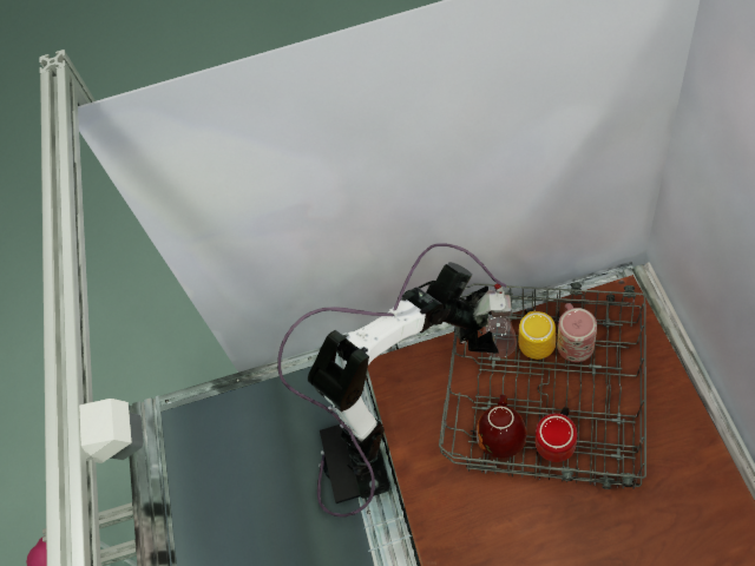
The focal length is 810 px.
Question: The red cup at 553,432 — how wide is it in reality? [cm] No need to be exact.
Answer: around 9 centimetres

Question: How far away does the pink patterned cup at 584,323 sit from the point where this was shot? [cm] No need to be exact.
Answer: around 183 centimetres

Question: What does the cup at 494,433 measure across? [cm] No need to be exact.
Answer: around 11 centimetres

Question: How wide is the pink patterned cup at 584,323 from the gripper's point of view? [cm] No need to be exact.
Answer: around 8 centimetres

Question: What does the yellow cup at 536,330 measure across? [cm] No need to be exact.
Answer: around 8 centimetres

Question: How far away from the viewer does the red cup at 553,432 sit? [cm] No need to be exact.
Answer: around 173 centimetres

